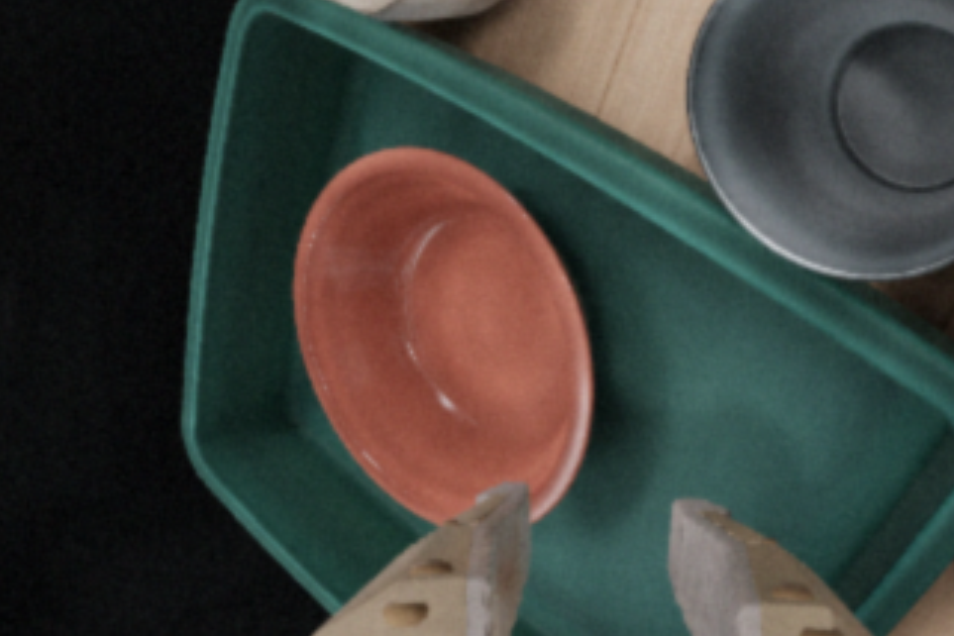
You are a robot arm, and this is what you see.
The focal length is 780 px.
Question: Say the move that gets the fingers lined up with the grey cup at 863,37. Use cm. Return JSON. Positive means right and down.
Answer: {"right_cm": 8.7, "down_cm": -12.8}

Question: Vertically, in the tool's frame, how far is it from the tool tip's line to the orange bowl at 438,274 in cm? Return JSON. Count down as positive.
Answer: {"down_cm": -2.3}

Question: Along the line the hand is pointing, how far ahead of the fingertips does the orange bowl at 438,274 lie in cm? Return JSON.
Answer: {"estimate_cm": 17.7}

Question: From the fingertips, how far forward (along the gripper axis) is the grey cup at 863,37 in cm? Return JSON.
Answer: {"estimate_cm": 8.0}

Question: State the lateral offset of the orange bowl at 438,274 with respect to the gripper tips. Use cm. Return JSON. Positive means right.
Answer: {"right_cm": -6.7}

